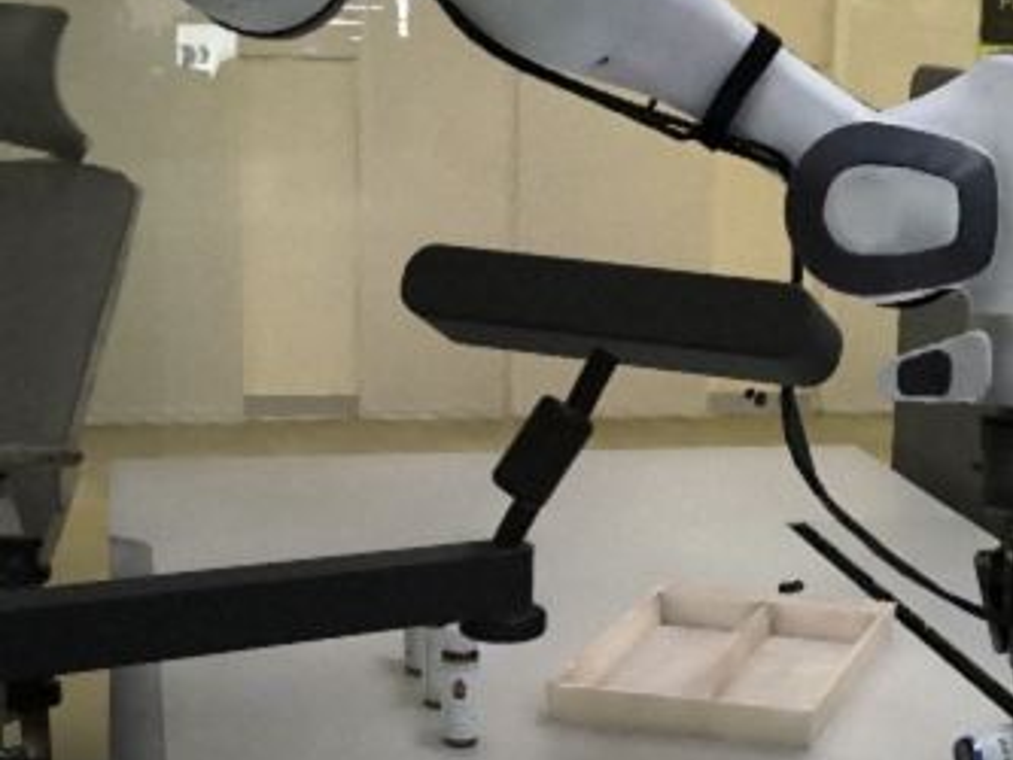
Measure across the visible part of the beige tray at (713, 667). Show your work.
Real span ≈ 19.8 cm
Edge pixels: (583, 650), (863, 677)
Span in pixels = √((863 - 583)² + (677 - 650)²) = 281 px
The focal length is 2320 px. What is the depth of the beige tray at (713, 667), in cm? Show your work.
Distance from the camera = focal length × real span / span in pixels = 2320 × 19.8 / 281 = 163.5 cm
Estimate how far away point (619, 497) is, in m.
2.203
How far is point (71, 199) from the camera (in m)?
2.591
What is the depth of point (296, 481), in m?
2.216
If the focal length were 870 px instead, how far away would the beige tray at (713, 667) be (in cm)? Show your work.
Distance from the camera = focal length × real span / span in pixels = 870 × 19.8 / 281 = 61.3 cm
